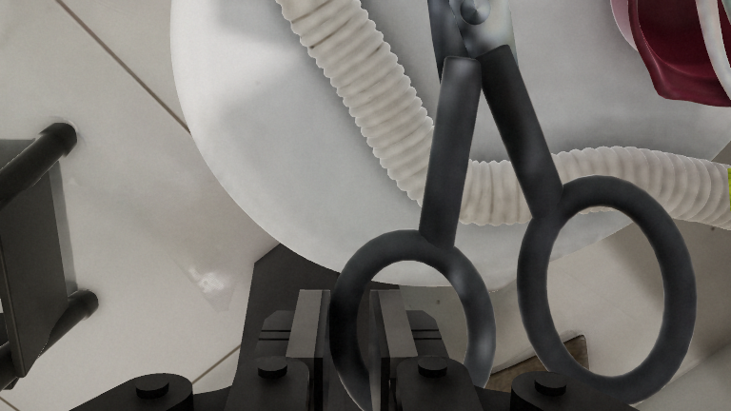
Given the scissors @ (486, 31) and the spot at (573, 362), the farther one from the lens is the spot at (573, 362).
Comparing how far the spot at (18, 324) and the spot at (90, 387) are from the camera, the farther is the spot at (90, 387).
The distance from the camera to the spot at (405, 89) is 408 mm.
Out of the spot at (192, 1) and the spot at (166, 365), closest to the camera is the spot at (192, 1).
